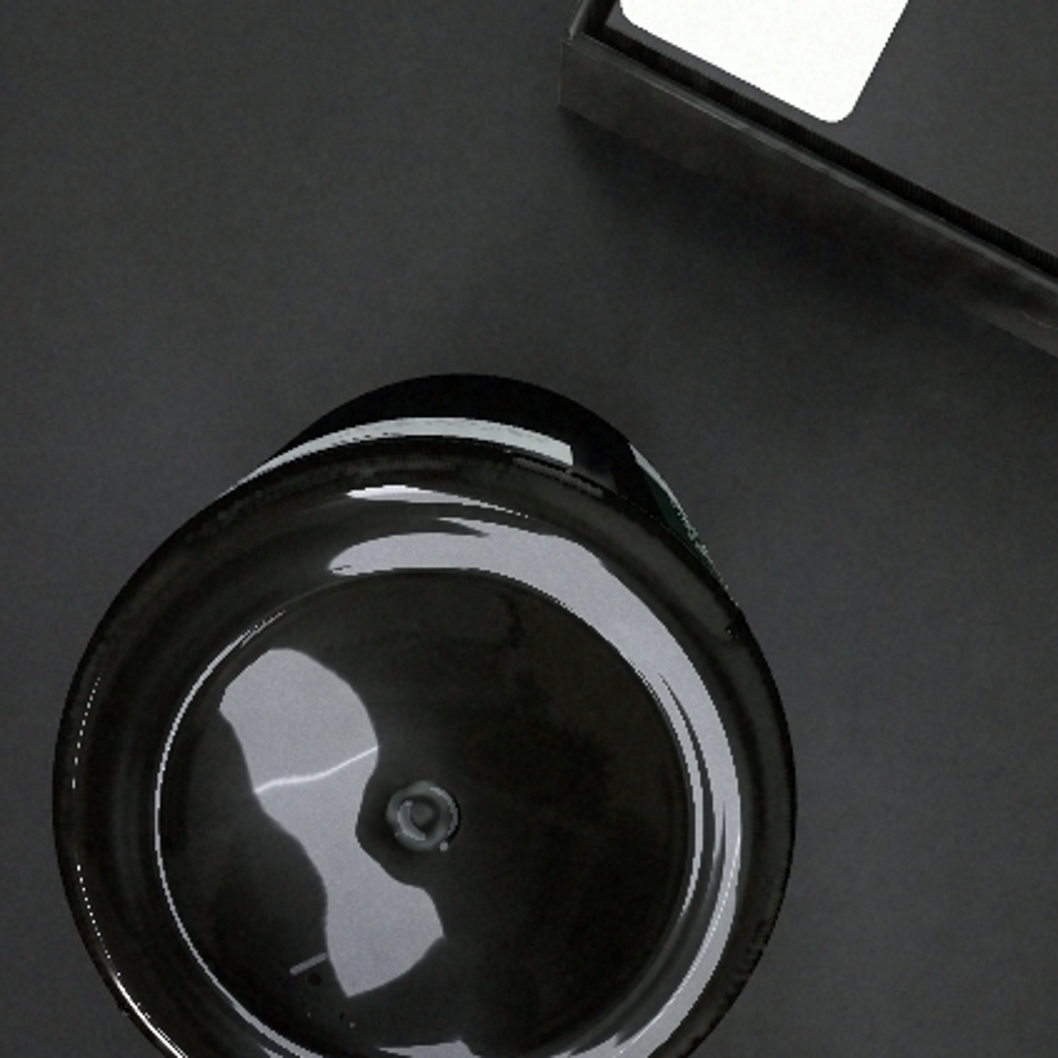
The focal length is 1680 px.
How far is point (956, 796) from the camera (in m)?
0.261
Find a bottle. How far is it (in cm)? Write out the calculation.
Location: (443, 854)
Edge pixels: (60, 726), (787, 726)
Size in pixels = 787 - 60 = 727 px
Physical size ≈ 6.0 cm
Depth = focal length × physical size / size in pixels = 1680 × 6.0 / 727 = 13.9 cm
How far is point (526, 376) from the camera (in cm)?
25.0
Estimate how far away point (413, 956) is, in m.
0.144
